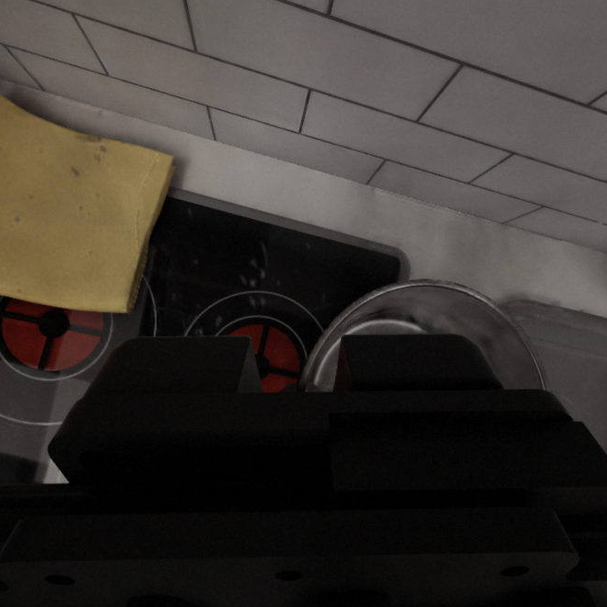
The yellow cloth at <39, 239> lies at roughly 19.3 cm from the camera.
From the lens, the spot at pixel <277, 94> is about 16.3 cm away.
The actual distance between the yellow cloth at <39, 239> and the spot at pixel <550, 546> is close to 23.6 cm.
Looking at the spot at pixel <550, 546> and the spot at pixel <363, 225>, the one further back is the spot at pixel <363, 225>.
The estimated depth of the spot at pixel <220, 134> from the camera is 21.3 cm.
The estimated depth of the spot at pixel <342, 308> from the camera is 22.2 cm.
